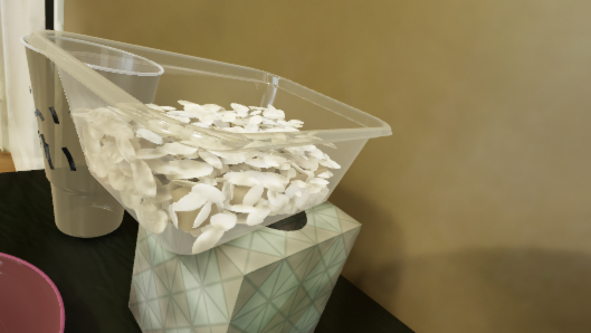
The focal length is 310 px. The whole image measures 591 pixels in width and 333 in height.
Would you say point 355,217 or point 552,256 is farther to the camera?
point 355,217

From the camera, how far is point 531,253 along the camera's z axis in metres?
0.26

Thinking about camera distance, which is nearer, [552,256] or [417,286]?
[552,256]

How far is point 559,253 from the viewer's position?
243 mm

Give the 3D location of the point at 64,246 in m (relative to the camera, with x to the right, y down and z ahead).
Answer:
(-0.215, 0.075, 0.290)

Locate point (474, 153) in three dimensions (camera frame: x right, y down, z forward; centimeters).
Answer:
(16.5, -1.2, 27.6)

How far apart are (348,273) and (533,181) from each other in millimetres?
219

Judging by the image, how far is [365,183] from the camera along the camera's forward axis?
348 millimetres

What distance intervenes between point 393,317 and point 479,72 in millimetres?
263

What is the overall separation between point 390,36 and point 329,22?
3.14 inches

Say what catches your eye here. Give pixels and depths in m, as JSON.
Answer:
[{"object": "clear plastic box", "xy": [192, 196], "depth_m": 0.120}]

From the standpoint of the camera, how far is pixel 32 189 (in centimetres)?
35.0

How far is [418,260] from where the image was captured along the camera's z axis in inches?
12.50

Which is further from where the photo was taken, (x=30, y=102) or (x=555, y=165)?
(x=30, y=102)

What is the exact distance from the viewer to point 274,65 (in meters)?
0.42

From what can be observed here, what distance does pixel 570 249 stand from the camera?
23.8 centimetres

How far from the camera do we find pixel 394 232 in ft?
1.09

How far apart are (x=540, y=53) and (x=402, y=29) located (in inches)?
4.69
